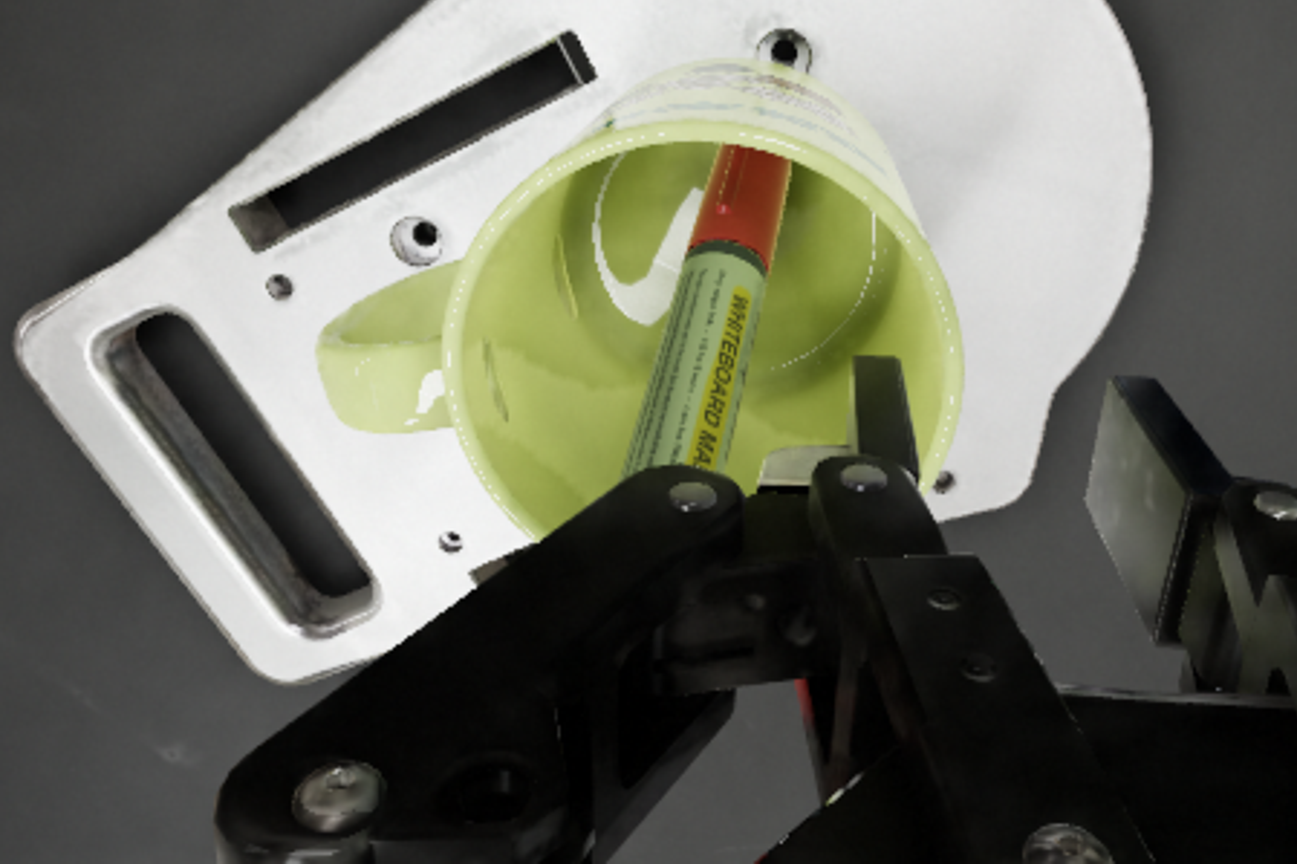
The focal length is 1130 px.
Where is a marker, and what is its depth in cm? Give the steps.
Location: (694, 377)
Edges: (656, 355), (744, 381)
Size in pixels = √((744 - 656)² + (381 - 355)²) = 92 px
True size ≈ 1.7 cm
Distance from the camera = focal length × true size / size in pixels = 1130 × 1.7 / 92 = 20.9 cm
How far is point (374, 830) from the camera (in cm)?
7.2
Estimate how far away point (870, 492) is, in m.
0.12
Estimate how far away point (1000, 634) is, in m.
0.09
